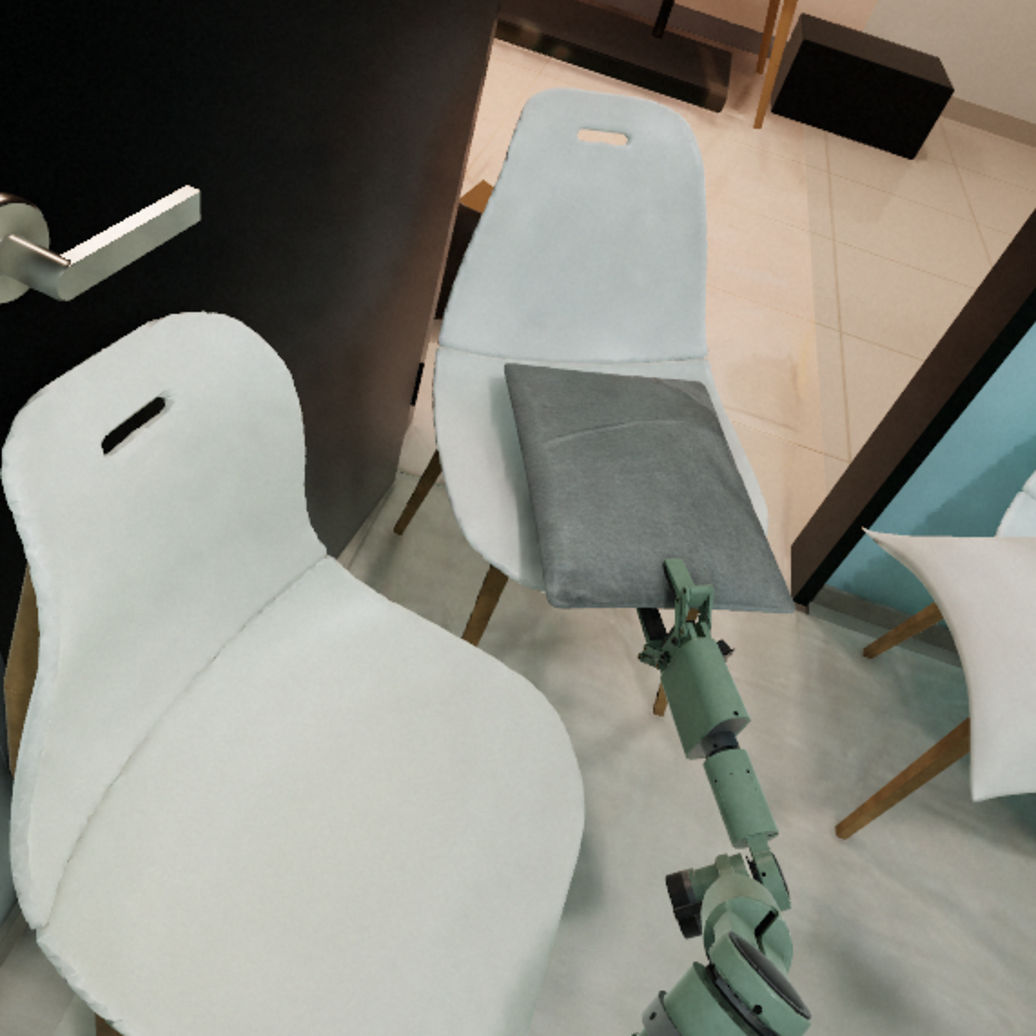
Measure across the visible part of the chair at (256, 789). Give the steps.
Actual span ≈ 44.9 cm
Edge pixels: (44, 954), (454, 635)
Span in the image = sqrt((454 - 44)^2 + (954 - 635)^2) = 519 px
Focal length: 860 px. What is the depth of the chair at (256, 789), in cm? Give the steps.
Distance from the camera = focal length * actual span / span in the image = 860 * 44.9 / 519 = 74.4 cm
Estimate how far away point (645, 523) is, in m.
1.008
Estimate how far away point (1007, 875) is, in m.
1.348
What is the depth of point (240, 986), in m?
0.641
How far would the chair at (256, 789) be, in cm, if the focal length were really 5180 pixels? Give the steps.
Distance from the camera = focal length * actual span / span in the image = 5180 * 44.9 / 519 = 448.1 cm
